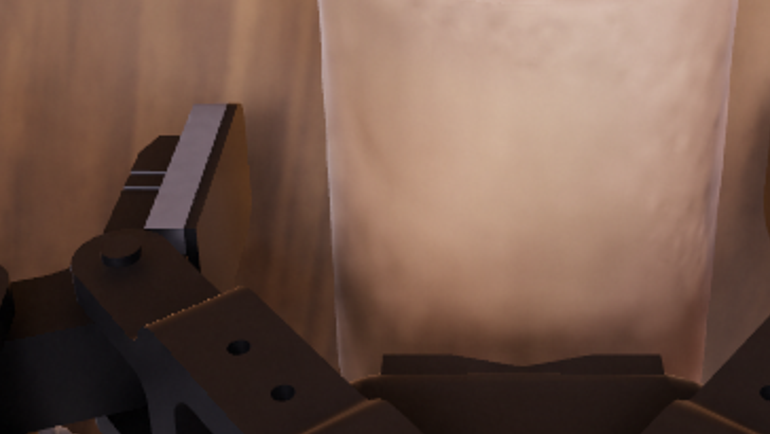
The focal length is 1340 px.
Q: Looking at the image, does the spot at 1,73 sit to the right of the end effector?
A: no
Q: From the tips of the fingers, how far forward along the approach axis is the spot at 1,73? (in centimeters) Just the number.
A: 2.1
